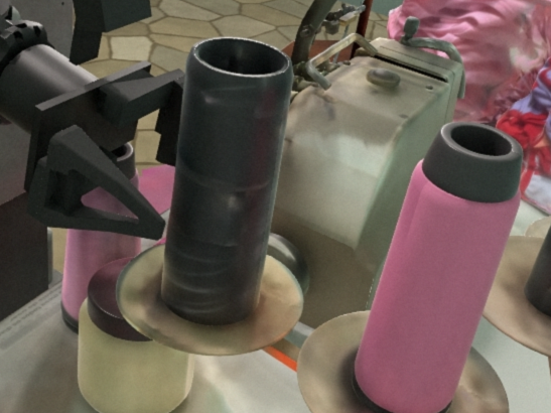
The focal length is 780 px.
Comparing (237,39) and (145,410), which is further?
(145,410)

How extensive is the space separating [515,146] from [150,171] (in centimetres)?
80.6

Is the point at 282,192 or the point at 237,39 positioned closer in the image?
the point at 237,39

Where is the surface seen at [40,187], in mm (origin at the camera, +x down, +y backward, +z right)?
(-11, -463, -139)

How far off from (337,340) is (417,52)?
41.0 centimetres

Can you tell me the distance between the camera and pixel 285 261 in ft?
2.20

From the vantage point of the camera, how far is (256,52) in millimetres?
459

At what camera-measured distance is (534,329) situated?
0.46m

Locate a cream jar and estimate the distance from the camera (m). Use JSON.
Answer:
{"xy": [134, 391], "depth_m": 0.588}

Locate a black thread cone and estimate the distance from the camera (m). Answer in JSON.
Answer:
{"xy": [226, 242], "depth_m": 0.466}

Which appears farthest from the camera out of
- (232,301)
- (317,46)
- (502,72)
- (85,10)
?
(317,46)

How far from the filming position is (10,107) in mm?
509

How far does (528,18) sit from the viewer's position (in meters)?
1.11

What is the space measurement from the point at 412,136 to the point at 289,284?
0.711 feet

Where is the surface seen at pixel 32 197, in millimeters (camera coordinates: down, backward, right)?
(-5, -472, -146)

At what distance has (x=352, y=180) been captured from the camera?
2.173 ft

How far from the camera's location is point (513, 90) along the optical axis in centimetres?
116.8

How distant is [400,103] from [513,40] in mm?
494

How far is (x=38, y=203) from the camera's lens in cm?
47.1

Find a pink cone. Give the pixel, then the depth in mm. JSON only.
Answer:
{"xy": [459, 277], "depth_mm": 382}
